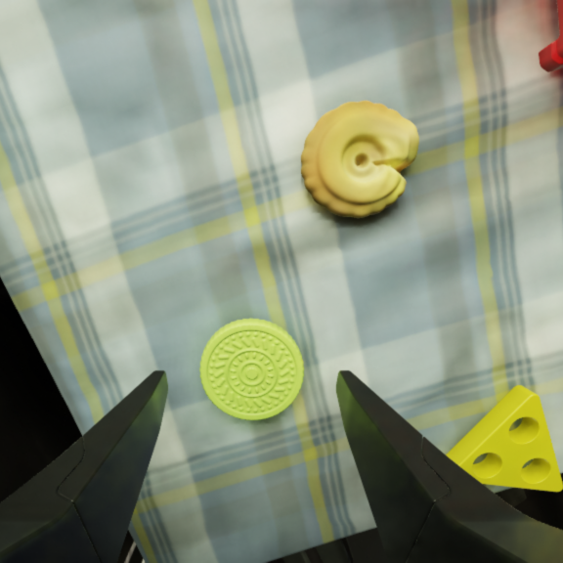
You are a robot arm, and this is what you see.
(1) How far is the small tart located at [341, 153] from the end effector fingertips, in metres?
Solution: ~0.091 metres
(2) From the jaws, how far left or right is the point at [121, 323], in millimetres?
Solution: 56 millimetres to the left
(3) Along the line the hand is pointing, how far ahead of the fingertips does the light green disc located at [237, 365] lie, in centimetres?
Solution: ~0.8 centimetres
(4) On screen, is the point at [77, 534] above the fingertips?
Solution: no
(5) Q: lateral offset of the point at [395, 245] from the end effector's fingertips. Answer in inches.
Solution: 2.3 inches to the right
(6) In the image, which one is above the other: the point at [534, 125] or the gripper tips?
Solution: the point at [534, 125]
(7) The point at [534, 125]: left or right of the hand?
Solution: right
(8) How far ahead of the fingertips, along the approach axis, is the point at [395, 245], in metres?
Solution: ~0.028 metres
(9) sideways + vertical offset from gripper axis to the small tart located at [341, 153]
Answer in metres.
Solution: 0.032 metres to the right, 0.081 metres up
